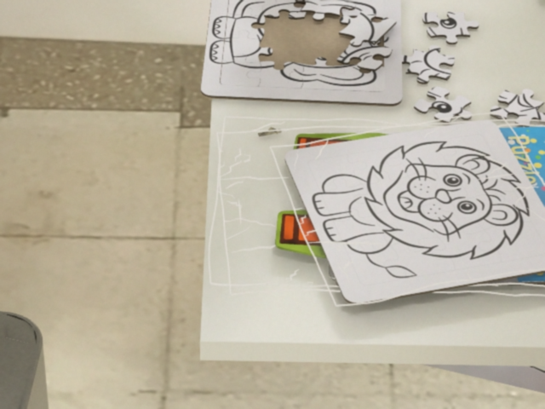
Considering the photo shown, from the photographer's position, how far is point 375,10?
1209 mm

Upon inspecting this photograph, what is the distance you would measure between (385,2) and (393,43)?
47 mm

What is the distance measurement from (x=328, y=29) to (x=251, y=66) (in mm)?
69

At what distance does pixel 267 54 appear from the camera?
3.834 ft

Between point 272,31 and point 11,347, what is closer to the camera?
point 272,31

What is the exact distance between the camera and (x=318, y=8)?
1205 mm

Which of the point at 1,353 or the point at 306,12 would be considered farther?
the point at 1,353

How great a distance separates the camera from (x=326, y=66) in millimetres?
1159

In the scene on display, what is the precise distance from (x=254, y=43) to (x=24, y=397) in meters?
0.807

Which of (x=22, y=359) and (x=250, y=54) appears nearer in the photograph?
(x=250, y=54)

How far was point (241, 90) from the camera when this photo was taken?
1.138 metres

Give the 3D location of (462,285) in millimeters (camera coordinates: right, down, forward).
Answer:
(106, 45, 984)

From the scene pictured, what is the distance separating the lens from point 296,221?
1.028m

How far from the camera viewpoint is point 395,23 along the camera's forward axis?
1.192 meters

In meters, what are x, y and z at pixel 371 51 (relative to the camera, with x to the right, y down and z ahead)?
(0.065, -0.101, 1.171)

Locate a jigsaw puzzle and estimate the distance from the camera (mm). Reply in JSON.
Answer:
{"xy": [229, 73], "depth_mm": 1151}

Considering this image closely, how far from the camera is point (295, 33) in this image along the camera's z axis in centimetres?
119.0

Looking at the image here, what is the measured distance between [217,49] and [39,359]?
832 millimetres
